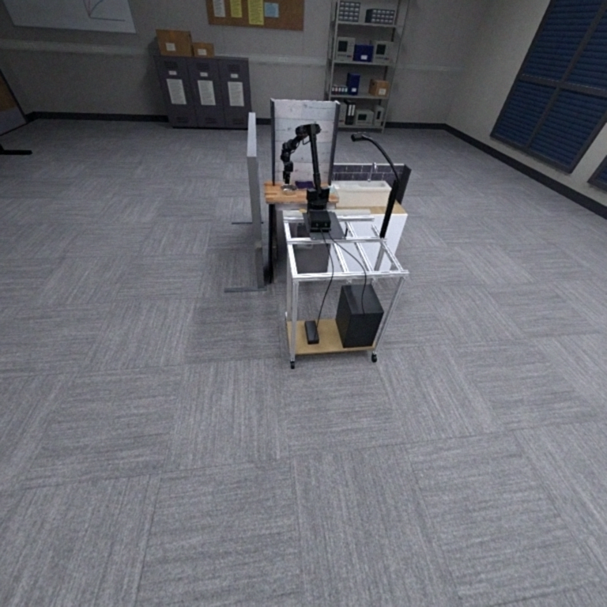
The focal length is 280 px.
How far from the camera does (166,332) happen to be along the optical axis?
63.23 inches

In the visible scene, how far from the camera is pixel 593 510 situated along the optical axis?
1092mm

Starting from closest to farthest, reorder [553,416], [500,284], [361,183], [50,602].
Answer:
[50,602]
[553,416]
[361,183]
[500,284]

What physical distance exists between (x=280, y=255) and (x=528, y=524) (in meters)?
1.661

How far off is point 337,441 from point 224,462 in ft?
1.561

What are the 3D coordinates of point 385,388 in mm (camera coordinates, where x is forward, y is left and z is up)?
(1422, -410, -426)

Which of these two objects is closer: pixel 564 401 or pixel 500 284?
pixel 564 401

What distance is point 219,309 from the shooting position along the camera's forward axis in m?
1.755

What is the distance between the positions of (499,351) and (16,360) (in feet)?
8.454

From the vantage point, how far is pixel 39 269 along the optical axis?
1936 millimetres

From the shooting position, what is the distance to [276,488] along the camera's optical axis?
109.2cm

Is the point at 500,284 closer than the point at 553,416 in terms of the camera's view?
No

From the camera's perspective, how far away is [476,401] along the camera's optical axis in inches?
55.00

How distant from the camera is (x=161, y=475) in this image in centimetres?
110.3

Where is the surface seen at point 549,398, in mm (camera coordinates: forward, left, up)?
(1427, -1240, -480)

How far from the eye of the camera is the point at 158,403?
1.308 metres

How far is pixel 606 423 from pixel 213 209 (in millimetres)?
3027

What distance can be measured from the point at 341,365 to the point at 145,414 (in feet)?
3.130

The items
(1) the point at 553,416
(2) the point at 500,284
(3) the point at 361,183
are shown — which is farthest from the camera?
(2) the point at 500,284

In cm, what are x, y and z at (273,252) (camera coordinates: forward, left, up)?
(208.3, 22.4, 37.5)

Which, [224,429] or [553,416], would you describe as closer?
[224,429]

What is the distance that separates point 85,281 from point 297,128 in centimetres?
167.4

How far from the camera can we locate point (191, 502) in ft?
3.432
